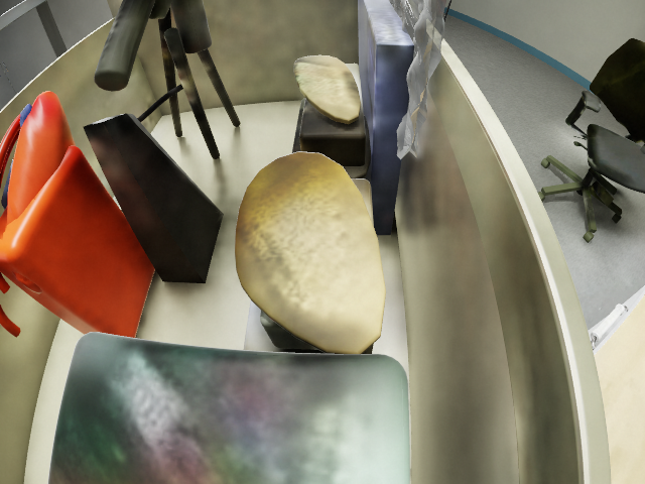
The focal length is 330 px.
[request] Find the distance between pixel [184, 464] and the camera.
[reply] It's roughly 0.080 metres from the lens.
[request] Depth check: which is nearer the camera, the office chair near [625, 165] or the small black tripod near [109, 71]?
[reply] The small black tripod is nearer.
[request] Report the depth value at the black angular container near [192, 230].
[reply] The black angular container near [192, 230] sits about 0.241 metres away.
